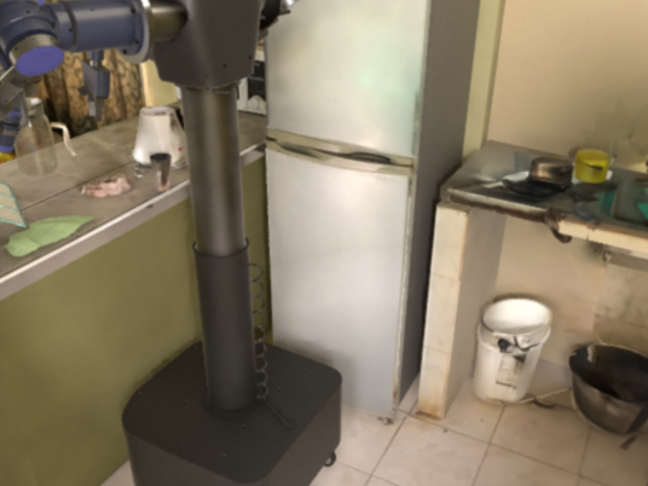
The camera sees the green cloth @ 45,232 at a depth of 1.80 m.
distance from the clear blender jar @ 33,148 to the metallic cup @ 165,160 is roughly 0.43 m
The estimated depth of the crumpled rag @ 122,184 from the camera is 2.06 m.
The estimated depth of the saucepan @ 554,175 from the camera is 2.18 m.
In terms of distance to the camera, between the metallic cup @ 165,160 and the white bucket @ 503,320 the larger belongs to the white bucket.
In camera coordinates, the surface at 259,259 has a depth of 2.95 m.
